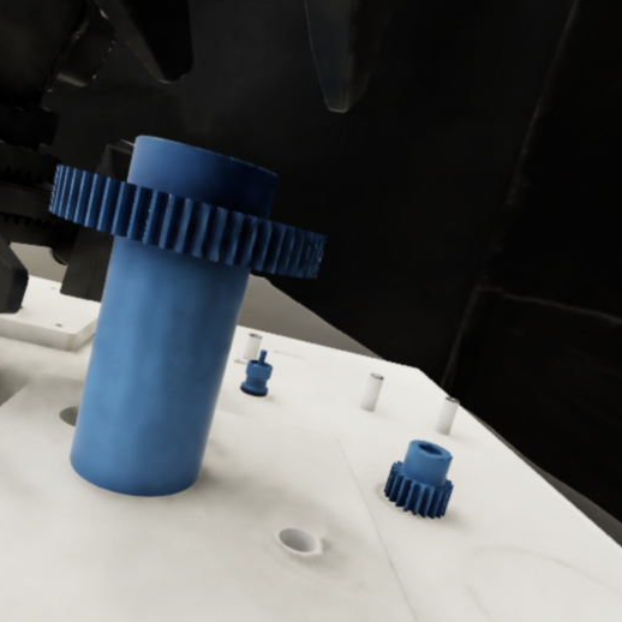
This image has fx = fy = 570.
<question>Is the small blue connector seen at <262, 372> nearer the camera than the large blue gear seen at <223, 187> is? Return a boolean.</question>
<answer>false</answer>
<question>i need the depth for the small blue gear seen at <423, 489>
Answer in inches.</question>
<answer>7.4</answer>
<question>which is deeper the spot at <180, 169> or the spot at <21, 130></question>
<answer>spot at <21, 130></answer>
<question>How far is the spot at <9, 376> from me, looking through this camera in inches?</question>
<answer>8.4</answer>
<question>Please tell me the depth of the large blue cylinder seen at <130, 417> as seen from the camera. Answer in inches.</question>
<answer>4.9</answer>
<question>Which lies at the greater depth: the spot at <532, 542> or the spot at <458, 600>?</question>
<answer>spot at <532, 542></answer>
<question>What's the camera's distance to the spot at <316, 461> in inches?</question>
<answer>7.0</answer>
<question>What is the depth value of the spot at <518, 590> in inches?</question>
<answer>6.4</answer>
